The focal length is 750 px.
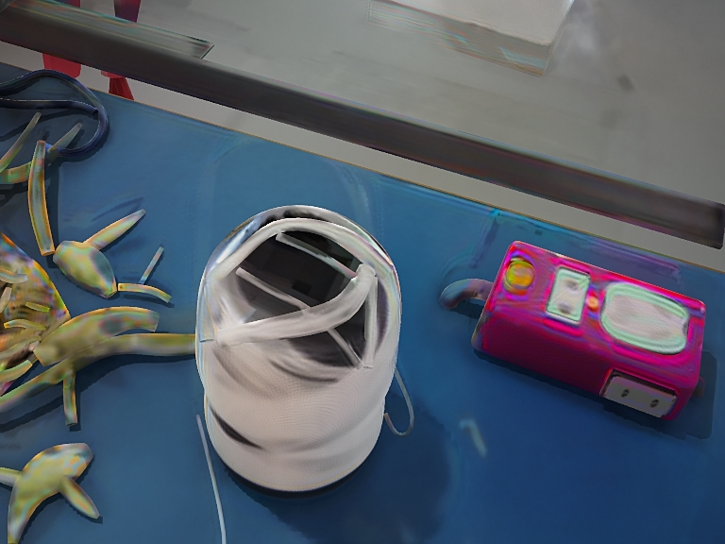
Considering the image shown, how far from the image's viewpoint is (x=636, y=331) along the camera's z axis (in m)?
0.33

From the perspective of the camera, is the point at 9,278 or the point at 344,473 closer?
the point at 344,473

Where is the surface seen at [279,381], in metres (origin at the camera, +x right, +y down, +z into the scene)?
(-0.027, 0.036, 0.246)

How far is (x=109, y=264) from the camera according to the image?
1.216ft

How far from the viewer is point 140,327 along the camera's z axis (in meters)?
0.34

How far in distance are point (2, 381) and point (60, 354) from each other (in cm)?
2.6

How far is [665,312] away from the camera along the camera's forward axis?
0.34 m

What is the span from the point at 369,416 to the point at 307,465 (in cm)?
3.0

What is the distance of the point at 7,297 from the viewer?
33.2 centimetres

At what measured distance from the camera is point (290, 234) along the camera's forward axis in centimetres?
27.8

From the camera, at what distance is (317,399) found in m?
0.25

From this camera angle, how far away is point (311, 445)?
271 millimetres

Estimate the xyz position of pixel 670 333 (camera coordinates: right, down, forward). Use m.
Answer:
(0.137, 0.028, 0.335)

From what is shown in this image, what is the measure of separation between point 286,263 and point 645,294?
17.9 cm

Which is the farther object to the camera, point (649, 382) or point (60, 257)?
point (60, 257)

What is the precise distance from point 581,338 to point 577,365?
0.01 m
